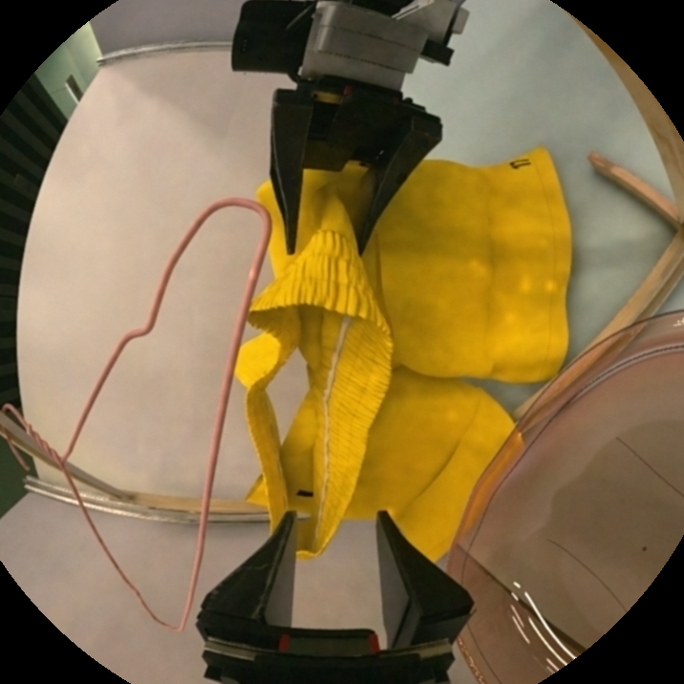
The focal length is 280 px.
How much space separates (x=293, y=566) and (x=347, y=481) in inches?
4.86

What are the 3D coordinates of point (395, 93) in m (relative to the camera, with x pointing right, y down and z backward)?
(0.032, -0.142, -0.111)

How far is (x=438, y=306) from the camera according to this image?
10.18 inches

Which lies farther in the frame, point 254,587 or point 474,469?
point 474,469

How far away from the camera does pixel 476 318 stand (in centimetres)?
26.4

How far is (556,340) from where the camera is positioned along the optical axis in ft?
0.701

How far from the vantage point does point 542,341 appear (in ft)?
0.726

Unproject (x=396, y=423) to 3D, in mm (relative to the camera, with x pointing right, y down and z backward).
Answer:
(62, 92, -297)

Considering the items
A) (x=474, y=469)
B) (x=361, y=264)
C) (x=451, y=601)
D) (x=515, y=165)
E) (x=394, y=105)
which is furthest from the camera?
(x=474, y=469)

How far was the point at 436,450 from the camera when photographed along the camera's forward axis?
328mm

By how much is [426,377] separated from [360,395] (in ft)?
0.399

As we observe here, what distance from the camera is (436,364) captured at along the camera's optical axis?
27.0cm

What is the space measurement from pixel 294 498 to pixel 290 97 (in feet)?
1.314

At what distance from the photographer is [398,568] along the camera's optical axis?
0.086 meters

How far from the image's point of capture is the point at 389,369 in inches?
7.46

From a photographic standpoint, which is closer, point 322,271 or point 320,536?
point 322,271

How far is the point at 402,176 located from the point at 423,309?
133 mm
